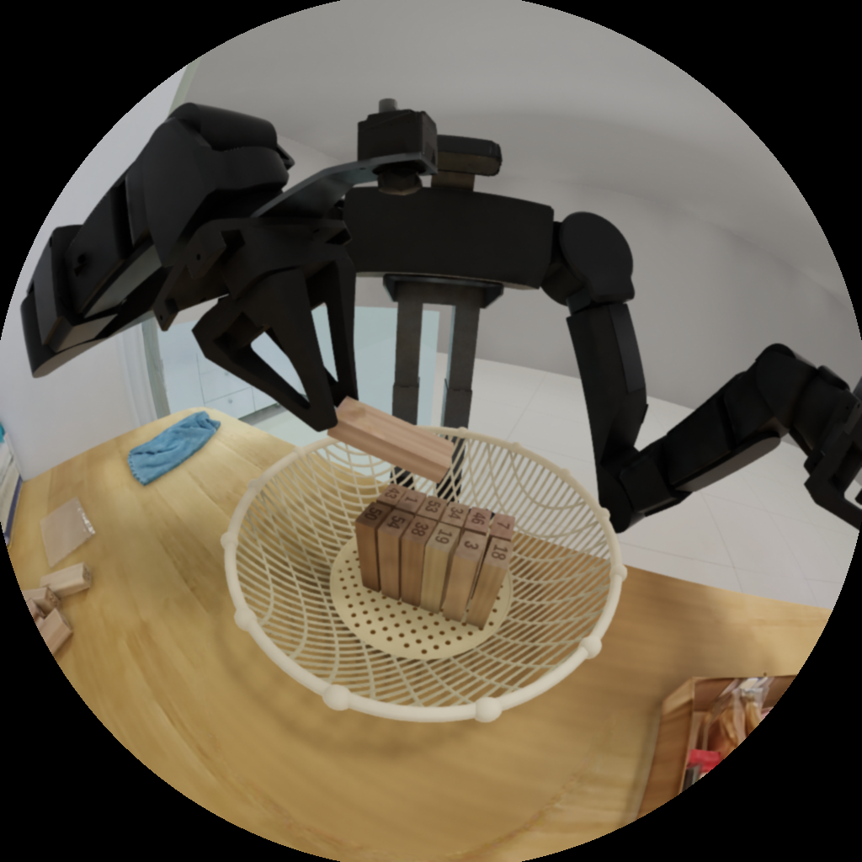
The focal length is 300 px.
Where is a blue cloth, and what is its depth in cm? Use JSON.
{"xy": [159, 463], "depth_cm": 28.4}
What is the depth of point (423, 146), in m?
0.073
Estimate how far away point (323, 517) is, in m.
0.231
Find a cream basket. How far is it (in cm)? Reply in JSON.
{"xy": [373, 619], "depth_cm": 17.1}
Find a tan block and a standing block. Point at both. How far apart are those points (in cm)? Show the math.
Tan block: at (408, 455), depth ≈ 15.3 cm
Standing block: at (485, 584), depth ≈ 15.2 cm
Difference across the image ≈ 8.4 cm
Depth difference = 15.3 − 15.2 = 0.1 cm
Straight-line distance = √(difference across the image² + depth difference²) = √(8.4² + 0.1²) = 8.4 cm
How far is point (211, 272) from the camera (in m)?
0.096
